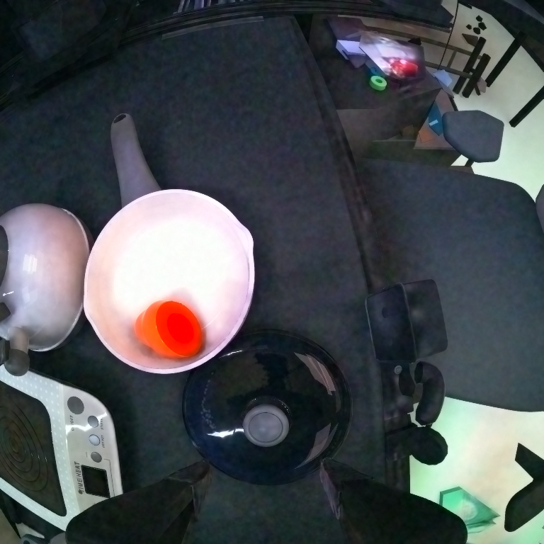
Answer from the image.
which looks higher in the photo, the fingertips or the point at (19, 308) the point at (19, 308)
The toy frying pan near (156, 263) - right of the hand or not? no
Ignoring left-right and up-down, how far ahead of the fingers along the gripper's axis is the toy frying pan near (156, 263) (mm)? 78 mm
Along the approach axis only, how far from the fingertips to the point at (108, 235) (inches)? 2.4 in
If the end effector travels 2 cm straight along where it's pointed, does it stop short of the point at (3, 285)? no
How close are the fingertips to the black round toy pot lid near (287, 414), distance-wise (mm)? 44 mm
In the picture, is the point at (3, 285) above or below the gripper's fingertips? above
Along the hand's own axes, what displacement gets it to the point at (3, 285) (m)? 0.173 m left / 0.087 m up / 0.010 m forward
